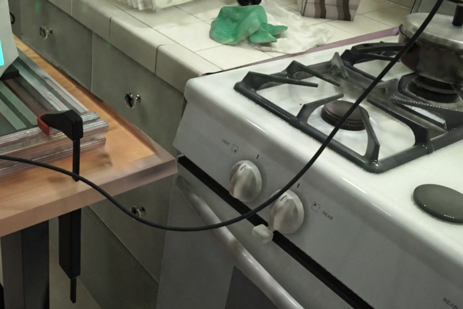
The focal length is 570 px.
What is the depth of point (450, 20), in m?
0.921
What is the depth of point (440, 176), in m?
0.695
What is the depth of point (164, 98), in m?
1.016
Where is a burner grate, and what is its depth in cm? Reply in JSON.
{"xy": [453, 122], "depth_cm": 79.9}
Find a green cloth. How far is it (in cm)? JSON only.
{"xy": [244, 25], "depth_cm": 99.8}
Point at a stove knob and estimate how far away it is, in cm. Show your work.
Position in the image: (248, 186)
Endpoints: (245, 160), (245, 201)
Apparent size = 201 - 160 = 41 px
Real size ≈ 5.5 cm
Depth = focal length × real size / apparent size = 570 × 5.5 / 41 = 76.5 cm
